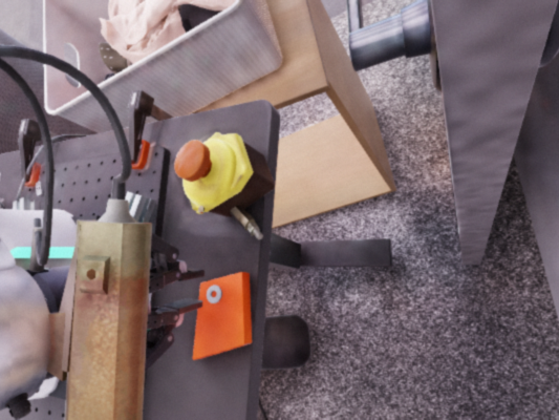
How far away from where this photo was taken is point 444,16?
15.3 cm

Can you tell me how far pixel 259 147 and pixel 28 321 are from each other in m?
0.299

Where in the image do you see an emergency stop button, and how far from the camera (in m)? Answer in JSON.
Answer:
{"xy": [223, 166], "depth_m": 0.376}

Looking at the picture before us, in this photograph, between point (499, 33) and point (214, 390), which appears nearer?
point (499, 33)

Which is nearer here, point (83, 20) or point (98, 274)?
point (98, 274)

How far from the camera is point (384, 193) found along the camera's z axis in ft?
3.880

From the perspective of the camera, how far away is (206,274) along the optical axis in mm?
450

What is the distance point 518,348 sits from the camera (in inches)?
37.71

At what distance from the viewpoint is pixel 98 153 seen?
583mm

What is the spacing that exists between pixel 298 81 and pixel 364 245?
0.614m

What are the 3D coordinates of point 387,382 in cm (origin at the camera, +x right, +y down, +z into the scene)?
(30.6, 48.8, 107.7)

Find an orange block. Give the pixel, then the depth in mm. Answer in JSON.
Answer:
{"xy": [228, 323], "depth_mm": 404}

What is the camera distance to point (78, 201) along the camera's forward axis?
1.833ft

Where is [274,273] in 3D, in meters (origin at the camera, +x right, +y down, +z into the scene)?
(-0.017, 0.217, 1.313)

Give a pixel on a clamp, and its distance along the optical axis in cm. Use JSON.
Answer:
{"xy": [28, 138], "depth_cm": 60.6}

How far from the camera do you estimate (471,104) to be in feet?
0.721

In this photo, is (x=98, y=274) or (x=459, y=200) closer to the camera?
(x=98, y=274)

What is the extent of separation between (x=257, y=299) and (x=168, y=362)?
0.133 m

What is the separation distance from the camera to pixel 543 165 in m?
0.762

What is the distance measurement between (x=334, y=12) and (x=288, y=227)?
83.5cm
